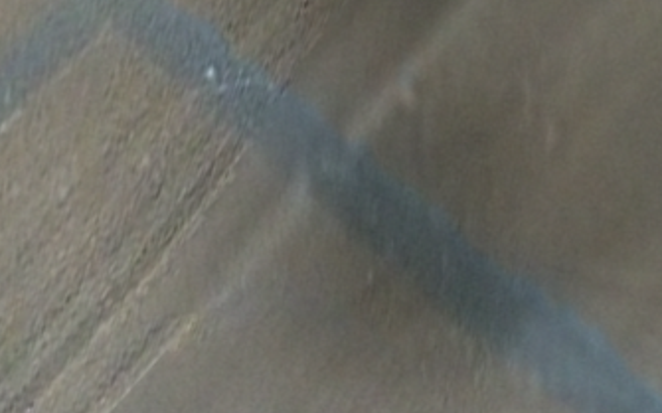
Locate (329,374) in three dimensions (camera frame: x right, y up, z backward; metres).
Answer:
(-0.001, -0.047, -0.261)

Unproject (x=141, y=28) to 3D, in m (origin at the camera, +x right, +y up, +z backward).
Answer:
(-0.059, 0.056, -0.280)

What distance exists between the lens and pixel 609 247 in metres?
0.273

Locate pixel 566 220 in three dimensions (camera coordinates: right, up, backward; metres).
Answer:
(0.069, -0.004, -0.275)

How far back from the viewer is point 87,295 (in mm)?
262

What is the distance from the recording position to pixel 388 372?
0.262 metres

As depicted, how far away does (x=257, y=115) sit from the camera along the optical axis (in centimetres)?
27.6

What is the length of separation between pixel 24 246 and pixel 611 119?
179mm

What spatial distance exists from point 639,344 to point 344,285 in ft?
0.278

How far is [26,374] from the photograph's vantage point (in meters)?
0.256

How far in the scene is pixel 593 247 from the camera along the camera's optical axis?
0.896 feet

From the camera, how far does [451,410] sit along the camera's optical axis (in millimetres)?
261

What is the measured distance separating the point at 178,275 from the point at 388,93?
0.084 metres

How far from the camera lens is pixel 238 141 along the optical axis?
10.80 inches

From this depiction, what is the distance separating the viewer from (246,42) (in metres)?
0.281
